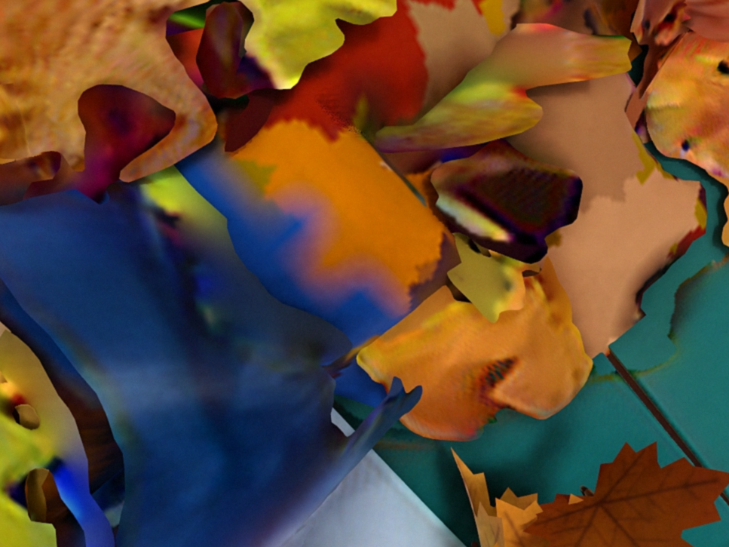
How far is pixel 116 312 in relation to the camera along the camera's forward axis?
0.132 meters

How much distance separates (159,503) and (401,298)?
0.074m

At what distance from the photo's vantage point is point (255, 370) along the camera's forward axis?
0.453 feet

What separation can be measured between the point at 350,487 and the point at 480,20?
0.162m

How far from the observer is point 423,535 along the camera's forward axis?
0.222 m

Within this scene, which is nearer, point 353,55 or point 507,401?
point 353,55

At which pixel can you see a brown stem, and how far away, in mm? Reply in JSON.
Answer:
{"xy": [627, 507], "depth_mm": 165}

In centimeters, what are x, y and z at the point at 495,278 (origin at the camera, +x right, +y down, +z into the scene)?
(4.0, 0.2, 18.3)

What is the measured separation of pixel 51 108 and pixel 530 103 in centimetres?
12.6

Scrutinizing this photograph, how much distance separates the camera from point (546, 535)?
0.166 meters

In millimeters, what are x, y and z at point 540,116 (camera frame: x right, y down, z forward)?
(51, -46, 174)

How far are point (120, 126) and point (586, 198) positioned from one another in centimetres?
13.7

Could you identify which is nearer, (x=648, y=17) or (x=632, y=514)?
(x=632, y=514)

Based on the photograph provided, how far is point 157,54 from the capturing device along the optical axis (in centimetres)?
12.7

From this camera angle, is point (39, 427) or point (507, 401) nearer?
point (39, 427)

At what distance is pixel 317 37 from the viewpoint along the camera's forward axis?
0.132 meters

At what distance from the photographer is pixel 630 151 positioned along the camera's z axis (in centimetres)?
19.4

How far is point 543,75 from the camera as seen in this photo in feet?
0.568

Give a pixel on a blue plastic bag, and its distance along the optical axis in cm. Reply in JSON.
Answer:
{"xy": [151, 309], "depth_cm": 13.4}
